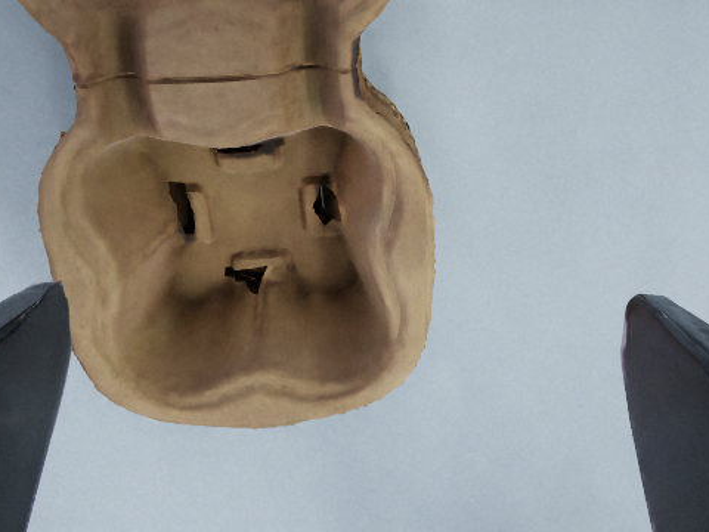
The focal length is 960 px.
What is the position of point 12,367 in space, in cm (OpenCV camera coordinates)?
(-4.6, 1.3, 12.8)

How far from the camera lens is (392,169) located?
0.258 m

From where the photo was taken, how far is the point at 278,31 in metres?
0.245

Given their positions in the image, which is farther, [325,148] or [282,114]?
[325,148]

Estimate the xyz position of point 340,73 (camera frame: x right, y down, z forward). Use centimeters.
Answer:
(-0.4, -4.9, 24.5)

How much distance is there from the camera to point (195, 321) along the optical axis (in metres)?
0.311

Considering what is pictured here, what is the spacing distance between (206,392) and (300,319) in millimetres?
39

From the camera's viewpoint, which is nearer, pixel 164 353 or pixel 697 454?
pixel 697 454

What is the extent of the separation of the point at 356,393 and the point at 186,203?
84mm

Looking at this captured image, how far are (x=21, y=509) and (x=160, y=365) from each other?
16.1 cm

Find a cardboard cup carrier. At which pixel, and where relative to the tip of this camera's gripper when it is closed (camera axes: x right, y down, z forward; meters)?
[104, 185], offset (-0.068, -0.025, 0.126)

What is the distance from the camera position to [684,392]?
0.124 metres

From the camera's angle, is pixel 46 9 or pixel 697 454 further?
pixel 46 9

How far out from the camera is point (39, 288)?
0.145 metres

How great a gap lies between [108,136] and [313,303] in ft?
0.299

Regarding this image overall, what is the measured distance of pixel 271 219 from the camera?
308 mm

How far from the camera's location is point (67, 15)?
24.2cm

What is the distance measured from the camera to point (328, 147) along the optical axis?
297mm
